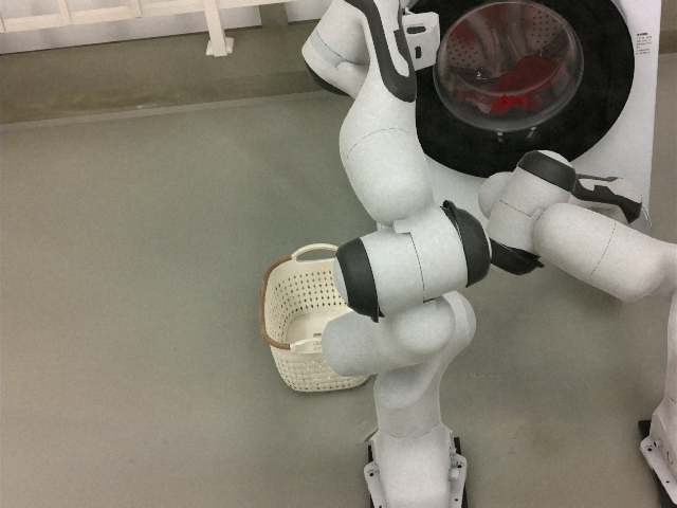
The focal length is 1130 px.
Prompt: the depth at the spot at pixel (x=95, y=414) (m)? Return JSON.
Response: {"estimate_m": 2.30}

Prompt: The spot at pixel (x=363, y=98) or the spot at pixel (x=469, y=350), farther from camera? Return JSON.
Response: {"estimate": "spot at pixel (x=469, y=350)"}

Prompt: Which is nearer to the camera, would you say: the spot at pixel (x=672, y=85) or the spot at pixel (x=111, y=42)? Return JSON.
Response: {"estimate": "spot at pixel (x=672, y=85)"}

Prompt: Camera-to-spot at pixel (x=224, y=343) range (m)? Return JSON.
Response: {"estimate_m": 2.42}

